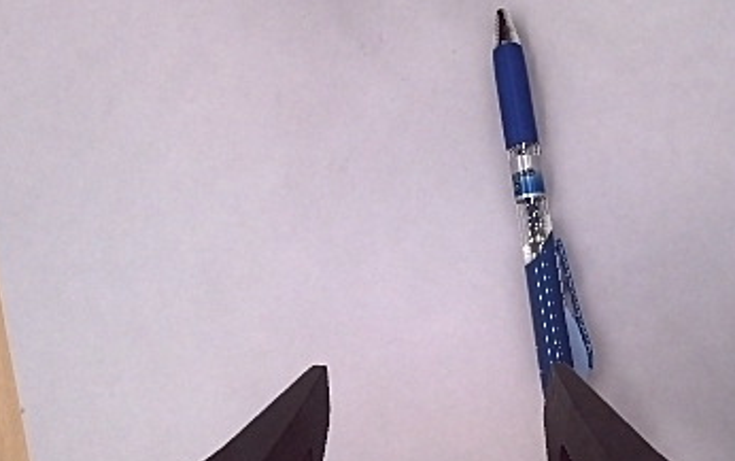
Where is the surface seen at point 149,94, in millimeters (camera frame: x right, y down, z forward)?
(-111, -72, 301)

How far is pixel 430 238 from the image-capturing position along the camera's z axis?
20.9cm

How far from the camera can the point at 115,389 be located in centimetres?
28.1

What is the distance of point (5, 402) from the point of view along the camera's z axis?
0.356 m

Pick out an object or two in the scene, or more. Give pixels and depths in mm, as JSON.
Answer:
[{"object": "blue click pen", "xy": [572, 345], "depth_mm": 172}]

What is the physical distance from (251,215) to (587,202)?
145 millimetres

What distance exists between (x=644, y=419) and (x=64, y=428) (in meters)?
0.266

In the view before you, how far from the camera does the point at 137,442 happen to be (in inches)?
10.59

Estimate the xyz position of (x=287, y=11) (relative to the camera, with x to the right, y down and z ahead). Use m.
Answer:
(-0.036, -0.104, 0.262)

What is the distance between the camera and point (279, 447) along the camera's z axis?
8.3 cm

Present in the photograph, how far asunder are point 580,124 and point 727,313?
0.076 meters

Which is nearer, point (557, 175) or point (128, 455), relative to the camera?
point (557, 175)

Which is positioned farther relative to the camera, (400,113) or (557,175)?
(400,113)

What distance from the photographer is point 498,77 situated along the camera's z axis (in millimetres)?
193

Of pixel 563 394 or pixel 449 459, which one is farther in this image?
pixel 449 459

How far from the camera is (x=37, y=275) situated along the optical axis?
323 mm

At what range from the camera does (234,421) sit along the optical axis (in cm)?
24.3

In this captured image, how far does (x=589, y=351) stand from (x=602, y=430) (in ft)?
0.329
